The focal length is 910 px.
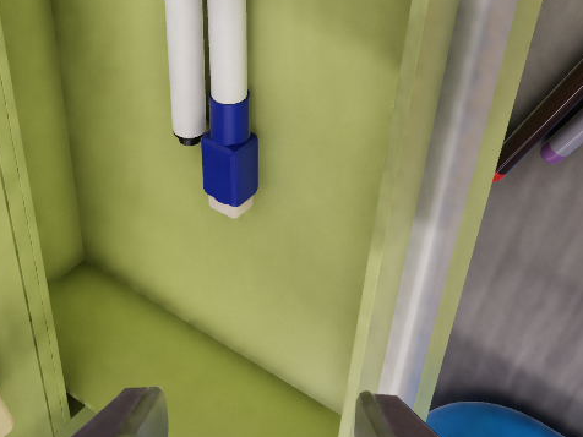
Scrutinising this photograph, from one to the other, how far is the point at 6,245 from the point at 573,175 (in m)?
0.193

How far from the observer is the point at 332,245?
26.9cm

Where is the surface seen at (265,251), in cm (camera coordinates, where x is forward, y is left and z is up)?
(29.0, 0.8, -1.1)

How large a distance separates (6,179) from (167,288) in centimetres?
11.2

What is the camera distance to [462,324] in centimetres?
39.2

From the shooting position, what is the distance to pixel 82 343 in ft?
1.083

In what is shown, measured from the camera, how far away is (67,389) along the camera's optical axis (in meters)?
0.315

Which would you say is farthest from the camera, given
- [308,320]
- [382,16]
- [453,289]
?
[308,320]

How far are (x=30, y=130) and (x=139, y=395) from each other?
189mm

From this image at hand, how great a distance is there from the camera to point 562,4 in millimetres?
289

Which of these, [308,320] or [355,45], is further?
[308,320]

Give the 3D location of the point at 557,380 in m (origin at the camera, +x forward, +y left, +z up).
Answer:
(0.376, -0.110, -0.067)

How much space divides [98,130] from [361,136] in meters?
0.110

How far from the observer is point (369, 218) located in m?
0.254

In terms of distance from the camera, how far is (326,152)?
9.85 inches

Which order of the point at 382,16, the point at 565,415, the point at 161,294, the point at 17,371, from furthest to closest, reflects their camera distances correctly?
the point at 565,415
the point at 161,294
the point at 17,371
the point at 382,16

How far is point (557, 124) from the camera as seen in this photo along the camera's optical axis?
0.313 m

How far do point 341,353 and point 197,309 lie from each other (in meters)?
0.064

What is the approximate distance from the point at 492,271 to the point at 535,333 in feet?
0.104

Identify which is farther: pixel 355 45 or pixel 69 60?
pixel 69 60

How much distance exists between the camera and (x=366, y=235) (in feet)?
0.848

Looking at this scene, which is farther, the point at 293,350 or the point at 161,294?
the point at 161,294

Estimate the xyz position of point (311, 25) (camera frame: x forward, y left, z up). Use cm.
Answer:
(22.9, -0.5, 4.9)
